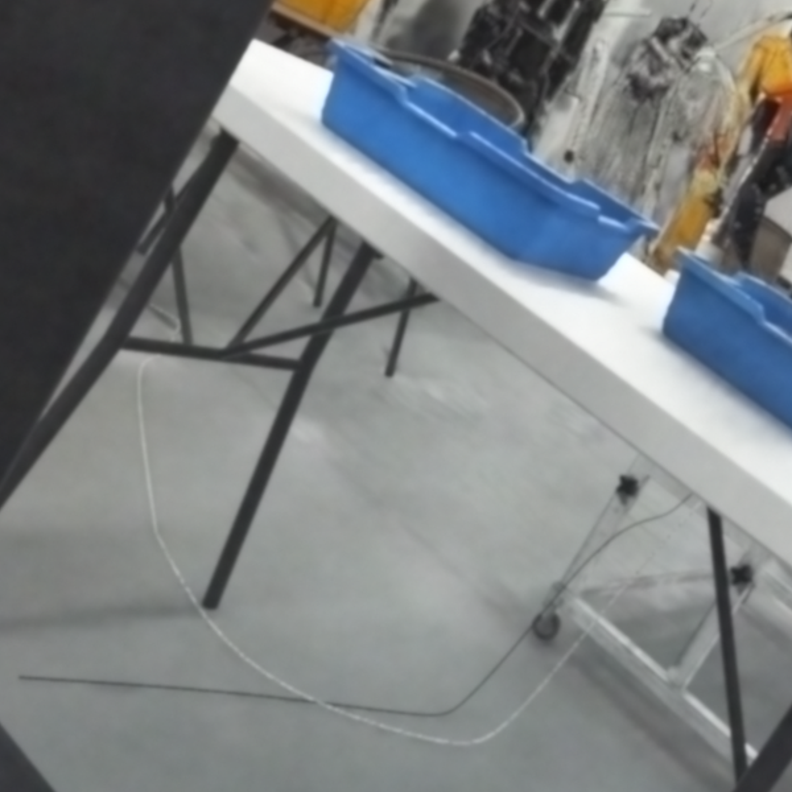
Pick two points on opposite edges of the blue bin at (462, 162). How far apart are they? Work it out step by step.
Physical size ≈ 32.9 cm
Edge pixels: (331, 77), (616, 263)
Size in pixels = sqrt((616 - 331)^2 + (263 - 77)^2) = 340 px
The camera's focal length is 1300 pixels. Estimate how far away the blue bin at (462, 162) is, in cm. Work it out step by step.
Distance from the camera = focal length * physical size / size in pixels = 1300 * 32.9 / 340 = 125.8 cm
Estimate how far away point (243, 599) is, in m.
1.962
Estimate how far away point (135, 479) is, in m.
2.122
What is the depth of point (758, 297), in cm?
138.2
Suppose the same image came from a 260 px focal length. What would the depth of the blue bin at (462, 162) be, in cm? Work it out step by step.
Distance from the camera = focal length * physical size / size in pixels = 260 * 32.9 / 340 = 25.2 cm
